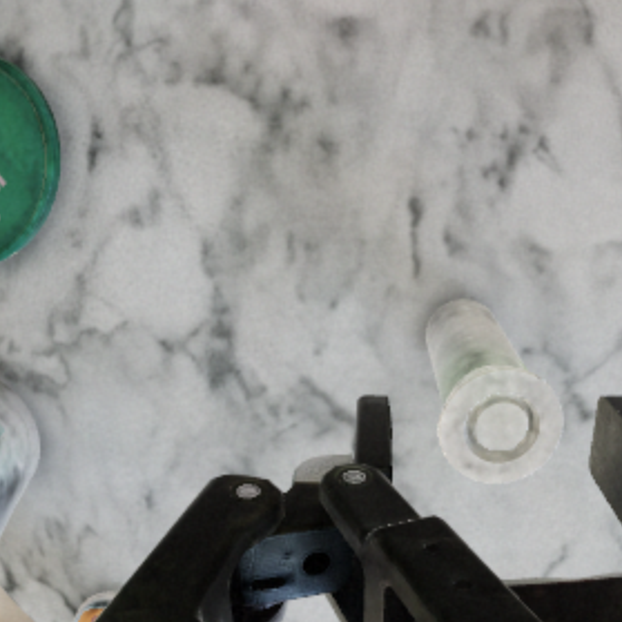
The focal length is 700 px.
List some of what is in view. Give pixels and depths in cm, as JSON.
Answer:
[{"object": "small white tube", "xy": [462, 342], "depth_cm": 21.8}]

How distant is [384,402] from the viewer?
158mm

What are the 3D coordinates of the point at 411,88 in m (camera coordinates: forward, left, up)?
(0.244, -0.035, 0.081)

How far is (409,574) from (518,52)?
207 millimetres

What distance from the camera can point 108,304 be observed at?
0.276 m

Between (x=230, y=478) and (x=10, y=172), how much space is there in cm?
19.2

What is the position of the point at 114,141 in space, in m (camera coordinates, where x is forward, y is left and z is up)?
(0.258, 0.076, 0.064)

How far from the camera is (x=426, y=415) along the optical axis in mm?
278

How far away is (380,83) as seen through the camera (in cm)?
24.5

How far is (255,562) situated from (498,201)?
18.0cm

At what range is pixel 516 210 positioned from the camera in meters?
0.253

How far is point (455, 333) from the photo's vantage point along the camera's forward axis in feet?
0.749

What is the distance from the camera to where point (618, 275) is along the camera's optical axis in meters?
0.257

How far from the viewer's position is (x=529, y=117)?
0.243m

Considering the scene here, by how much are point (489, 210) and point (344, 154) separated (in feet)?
0.189
